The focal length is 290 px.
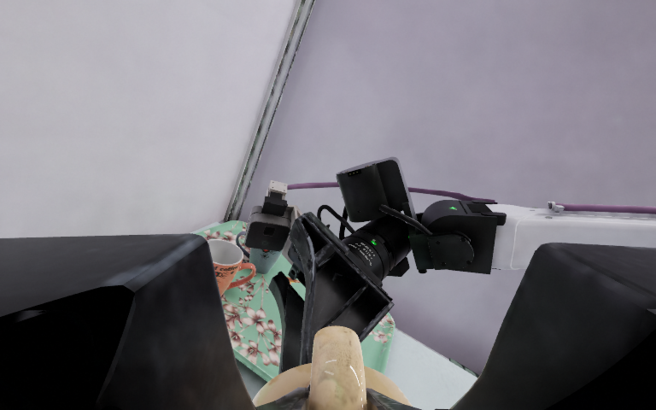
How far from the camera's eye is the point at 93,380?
0.013 meters

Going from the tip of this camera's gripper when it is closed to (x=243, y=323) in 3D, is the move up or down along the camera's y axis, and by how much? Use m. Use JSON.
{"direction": "down", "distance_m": 0.128}

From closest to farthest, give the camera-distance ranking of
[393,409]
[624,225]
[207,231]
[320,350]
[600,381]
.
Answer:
[600,381], [393,409], [320,350], [624,225], [207,231]

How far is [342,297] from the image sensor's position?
0.727ft

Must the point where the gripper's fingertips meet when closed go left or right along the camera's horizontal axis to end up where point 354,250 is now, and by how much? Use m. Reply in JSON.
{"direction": "right", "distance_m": 0.022}

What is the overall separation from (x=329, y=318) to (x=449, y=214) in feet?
0.501

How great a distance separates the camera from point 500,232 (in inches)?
10.58

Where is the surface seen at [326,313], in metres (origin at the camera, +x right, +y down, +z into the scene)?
(-0.001, 0.078, 0.208)

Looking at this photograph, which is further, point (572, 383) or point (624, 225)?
point (624, 225)

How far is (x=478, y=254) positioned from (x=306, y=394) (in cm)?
23.6

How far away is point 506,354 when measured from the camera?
0.99 inches

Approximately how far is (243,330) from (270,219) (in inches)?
10.66

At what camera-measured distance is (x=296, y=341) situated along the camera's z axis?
25.0cm

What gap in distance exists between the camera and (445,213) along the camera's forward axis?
0.927 ft

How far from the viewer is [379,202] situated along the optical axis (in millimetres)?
300

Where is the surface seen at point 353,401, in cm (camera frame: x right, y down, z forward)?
(0.7, 5.5, 8.1)

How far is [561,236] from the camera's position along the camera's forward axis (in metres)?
0.261

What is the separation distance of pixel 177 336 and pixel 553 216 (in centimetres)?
33.5

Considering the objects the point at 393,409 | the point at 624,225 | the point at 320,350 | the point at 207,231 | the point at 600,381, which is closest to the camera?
the point at 600,381

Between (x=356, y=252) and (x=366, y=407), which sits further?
(x=356, y=252)

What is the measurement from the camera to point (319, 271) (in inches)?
9.08

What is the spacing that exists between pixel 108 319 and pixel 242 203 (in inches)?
30.70

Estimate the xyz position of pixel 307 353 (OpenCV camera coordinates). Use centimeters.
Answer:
(-1.3, 9.3, 18.2)

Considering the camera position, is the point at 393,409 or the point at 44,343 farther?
the point at 393,409

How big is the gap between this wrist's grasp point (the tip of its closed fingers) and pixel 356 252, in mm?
165

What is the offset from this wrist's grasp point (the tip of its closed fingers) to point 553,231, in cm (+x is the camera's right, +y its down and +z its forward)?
(20.1, -4.3, 15.3)
